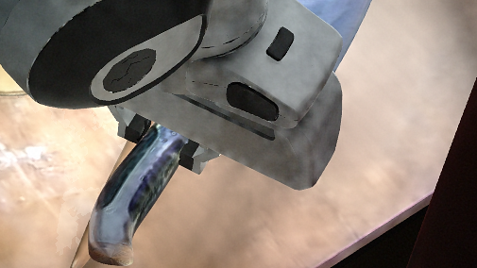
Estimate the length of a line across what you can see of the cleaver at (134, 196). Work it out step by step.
Actual span: about 3.1 cm
Edge pixels: (106, 182), (153, 205)
Span in the image = sqrt((153 - 106)^2 + (205 - 182)^2) = 52 px
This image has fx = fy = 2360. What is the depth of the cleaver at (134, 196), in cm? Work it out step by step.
Distance from the camera = focal length * actual span / span in the image = 2360 * 3.1 / 52 = 140.7 cm
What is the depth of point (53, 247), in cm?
149.1
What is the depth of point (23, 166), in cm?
152.1
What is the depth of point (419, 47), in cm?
160.2
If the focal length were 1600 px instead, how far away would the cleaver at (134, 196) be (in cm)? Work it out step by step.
Distance from the camera = focal length * actual span / span in the image = 1600 * 3.1 / 52 = 95.4 cm
